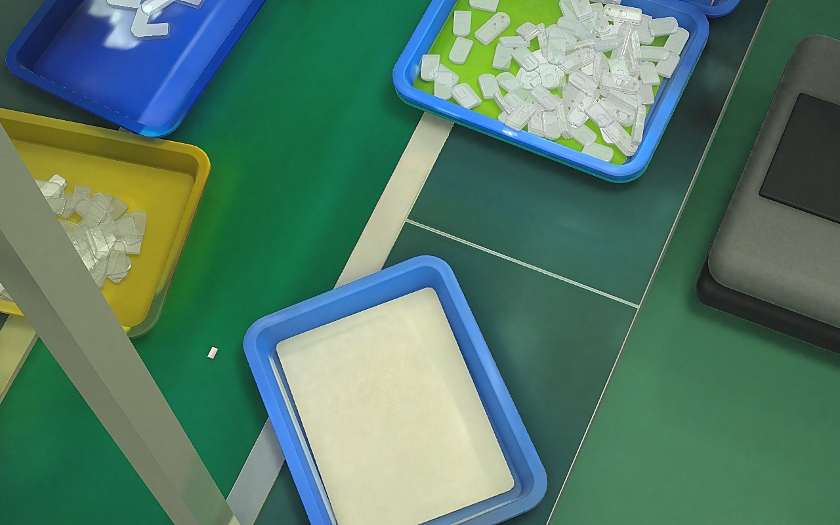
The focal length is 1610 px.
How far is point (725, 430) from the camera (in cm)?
254.4
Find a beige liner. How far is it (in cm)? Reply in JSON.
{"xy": [394, 437], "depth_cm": 179.5}
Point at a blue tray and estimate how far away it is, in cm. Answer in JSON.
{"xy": [301, 315], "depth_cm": 183.9}
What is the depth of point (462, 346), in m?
1.833
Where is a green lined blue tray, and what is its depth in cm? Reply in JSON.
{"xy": [415, 49], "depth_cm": 196.4}
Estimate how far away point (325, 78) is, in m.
2.031
